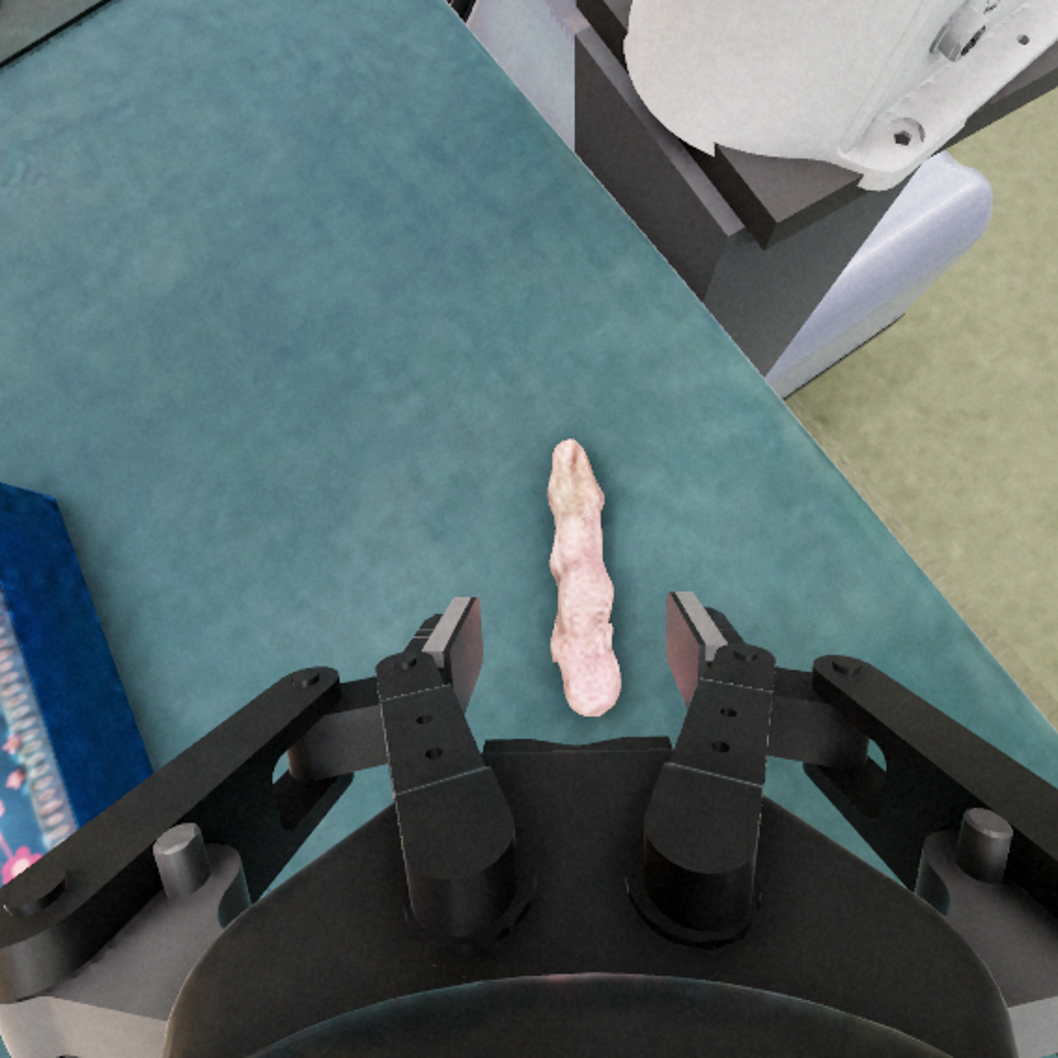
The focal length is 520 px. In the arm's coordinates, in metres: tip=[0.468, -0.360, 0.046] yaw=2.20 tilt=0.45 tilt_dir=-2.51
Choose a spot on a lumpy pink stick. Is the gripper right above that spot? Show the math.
Lumpy pink stick: pixel (575, 534)
Going straight down, the gripper lands at: (573, 630)
Gap right in the image ≈ 0.001 m
Gap up in the image ≈ 0.036 m
Image right, in the arm's axes = (cos(yaw), sin(yaw)) = (cos(2.20), sin(2.20)) = (-0.589, 0.808)
Image up, in the arm's axes = (-sin(yaw), cos(yaw)) = (-0.808, -0.589)
Move = gap right × image right + gap up × image up = 0.001 × (-0.589, 0.808) + 0.036 × (-0.808, -0.589) = (-0.030, -0.020) m
Target = tip + move = (0.468, -0.360) + (-0.030, -0.020) = (0.438, -0.380) m
Distance to move = √((-0.030)² + (-0.020)²) = 0.036 m
Lined up (within 0.02 m)? 0.036 ≥ 0.02, so no
